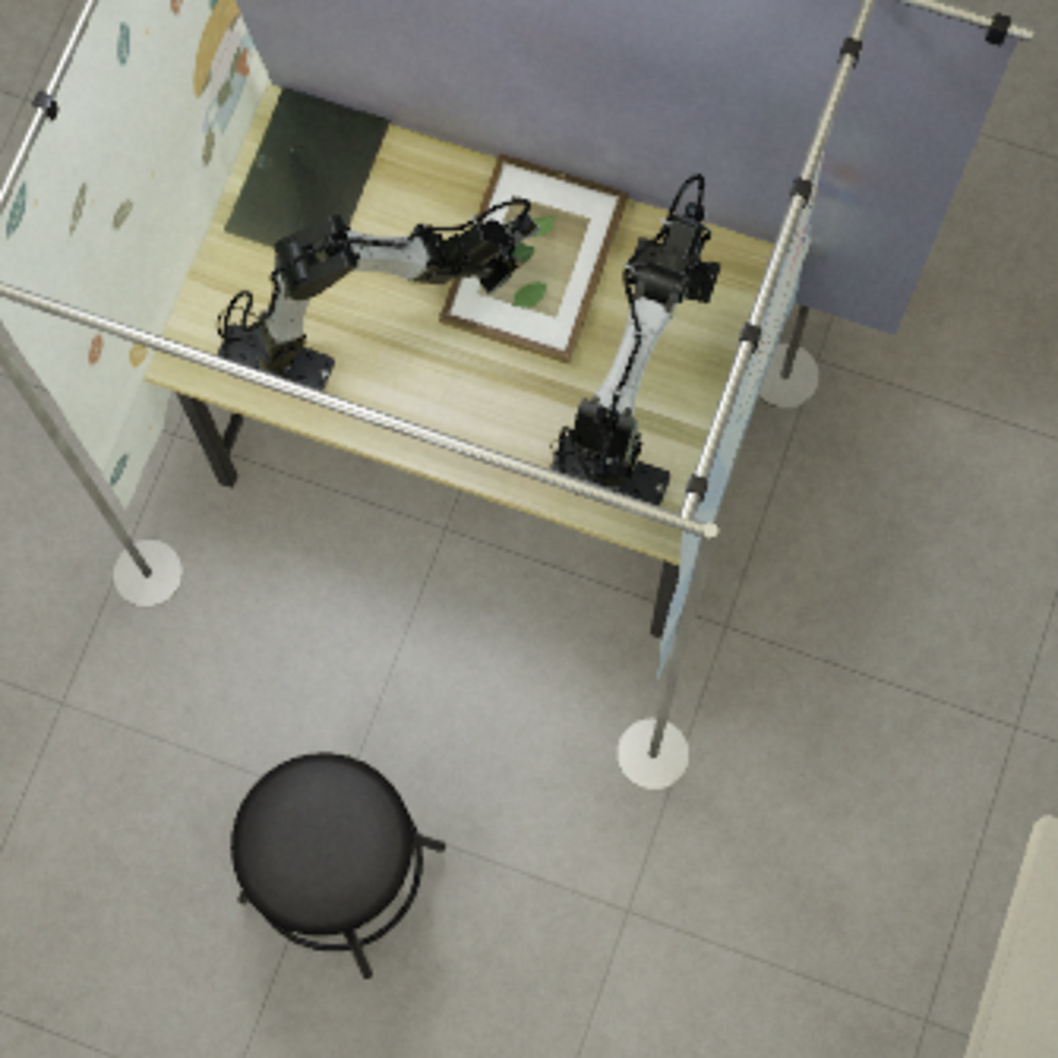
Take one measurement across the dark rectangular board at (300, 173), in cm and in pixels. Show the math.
Physical span ≈ 20.3 cm
Edges: (256, 156), (359, 196)
Span in the image = √((359 - 256)² + (196 - 156)²) = 110 px
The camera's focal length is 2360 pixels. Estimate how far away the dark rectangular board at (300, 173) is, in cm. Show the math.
Distance = focal length · physical span / span in the image = 2360 · 20.3 / 110 = 435.5 cm
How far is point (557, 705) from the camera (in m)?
4.69
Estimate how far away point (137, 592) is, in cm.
478.7
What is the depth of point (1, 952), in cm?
459.8
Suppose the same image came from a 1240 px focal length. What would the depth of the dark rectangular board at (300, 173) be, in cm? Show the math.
Distance = focal length · physical span / span in the image = 1240 · 20.3 / 110 = 228.8 cm
